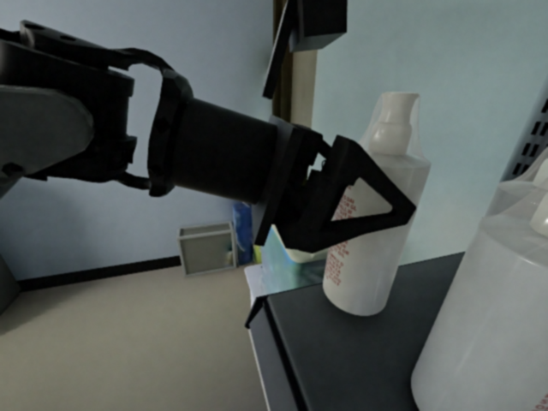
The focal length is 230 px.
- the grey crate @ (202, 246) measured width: 0.43 meters
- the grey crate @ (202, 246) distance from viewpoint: 1.84 meters
